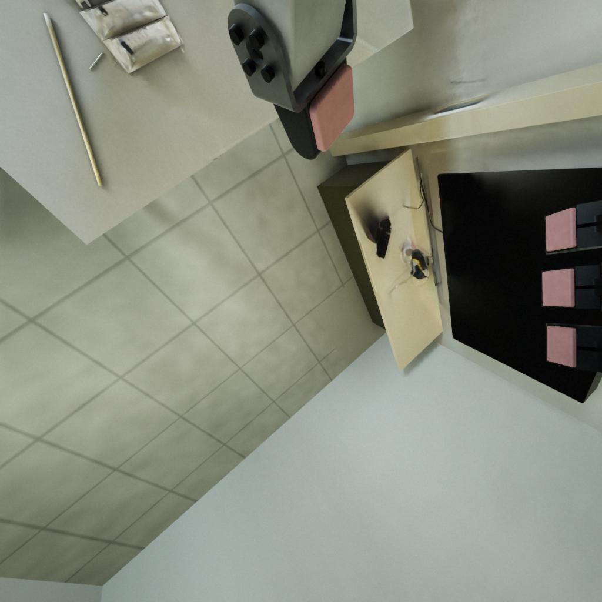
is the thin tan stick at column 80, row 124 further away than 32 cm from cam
yes
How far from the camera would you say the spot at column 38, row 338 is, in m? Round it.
1.11 m
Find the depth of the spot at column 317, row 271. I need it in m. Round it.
1.68 m
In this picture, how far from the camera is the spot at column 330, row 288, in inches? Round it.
70 in
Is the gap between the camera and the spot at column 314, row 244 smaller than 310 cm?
yes
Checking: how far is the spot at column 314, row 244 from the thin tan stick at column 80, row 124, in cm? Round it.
126 cm
